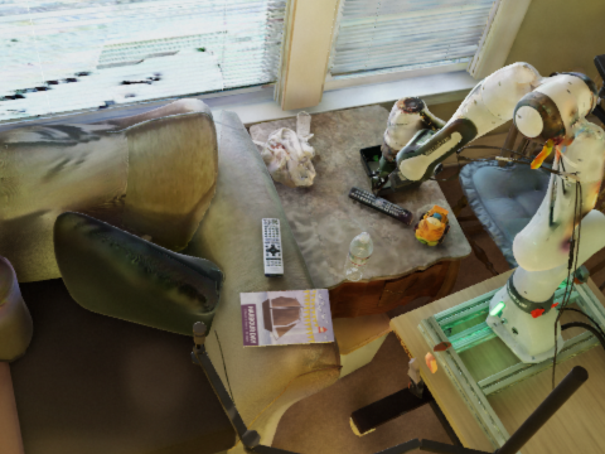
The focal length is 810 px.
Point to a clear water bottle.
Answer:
(359, 262)

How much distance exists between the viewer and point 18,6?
219.5 centimetres

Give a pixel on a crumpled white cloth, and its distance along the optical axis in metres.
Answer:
[291, 162], 2.522 metres

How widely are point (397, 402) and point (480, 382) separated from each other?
0.673 metres

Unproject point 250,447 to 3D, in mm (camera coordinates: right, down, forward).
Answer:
(-105, 443, 1643)

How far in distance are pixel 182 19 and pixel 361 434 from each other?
1.381 meters

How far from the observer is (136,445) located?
2.137m

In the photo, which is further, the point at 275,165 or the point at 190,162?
the point at 275,165

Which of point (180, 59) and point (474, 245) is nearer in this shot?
point (180, 59)

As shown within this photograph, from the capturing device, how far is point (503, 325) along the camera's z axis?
82.00 inches

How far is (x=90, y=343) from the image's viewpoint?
2.273 m

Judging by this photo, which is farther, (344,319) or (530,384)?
(344,319)

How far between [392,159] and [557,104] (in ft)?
1.806

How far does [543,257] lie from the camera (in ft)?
5.870

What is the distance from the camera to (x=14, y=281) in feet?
6.824

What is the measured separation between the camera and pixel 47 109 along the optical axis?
254.5 centimetres

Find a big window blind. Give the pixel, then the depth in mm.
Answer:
[46, 81], 2452 mm

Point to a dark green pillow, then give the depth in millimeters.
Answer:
[82, 256], 2115 millimeters

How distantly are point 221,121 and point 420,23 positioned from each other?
744 mm

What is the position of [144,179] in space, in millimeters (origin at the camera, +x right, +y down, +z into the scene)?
(-420, -125, 2221)

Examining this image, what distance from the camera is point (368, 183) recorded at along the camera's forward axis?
7.310ft
